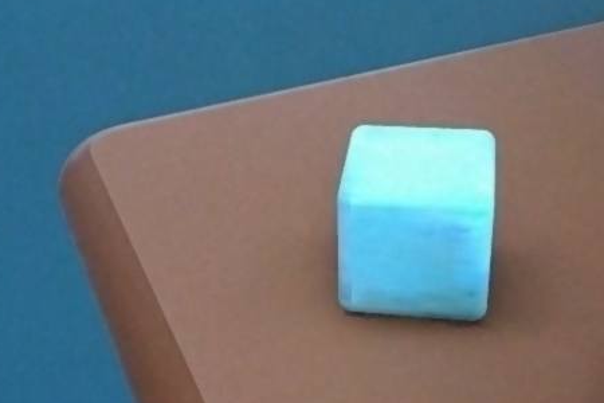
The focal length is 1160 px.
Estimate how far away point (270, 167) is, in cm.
24.7
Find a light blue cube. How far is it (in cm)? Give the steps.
Position in the image: (430, 267)
Endpoints: (411, 315), (419, 127)
Apparent size = √((419 − 411)² + (315 − 127)²) = 188 px
Physical size ≈ 3.3 cm
Distance = focal length × physical size / apparent size = 1160 × 3.3 / 188 = 20.4 cm
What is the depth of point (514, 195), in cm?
23.0
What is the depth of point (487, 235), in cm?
18.7
